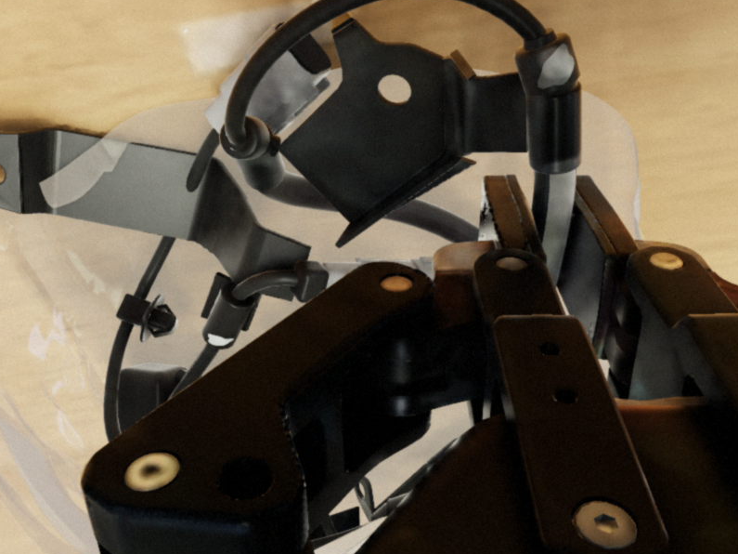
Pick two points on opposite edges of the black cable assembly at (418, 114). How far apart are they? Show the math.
Physical size: about 6.4 cm
Edge pixels: (236, 81), (581, 144)
Size in the image = sqrt((581 - 236)^2 + (144 - 81)^2) = 351 px
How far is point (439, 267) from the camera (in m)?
0.13
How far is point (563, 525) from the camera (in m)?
0.07
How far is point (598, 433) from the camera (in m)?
0.08
